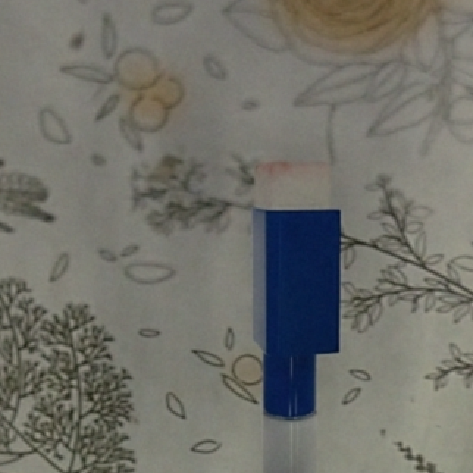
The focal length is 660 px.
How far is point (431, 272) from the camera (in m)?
0.15
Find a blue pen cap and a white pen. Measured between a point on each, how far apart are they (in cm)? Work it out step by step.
Blue pen cap: at (295, 301), depth ~ 10.0 cm
White pen: at (288, 445), depth ~ 10.4 cm
Difference across the image ~ 2.3 cm
Depth difference = 10.4 - 10.0 = 0.4 cm
Total distance = sqrt(difference across the image**2 + depth difference**2) = sqrt(2.3**2 + 0.4**2) = 2.3 cm
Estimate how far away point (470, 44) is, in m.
0.14
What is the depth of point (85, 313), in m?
0.15
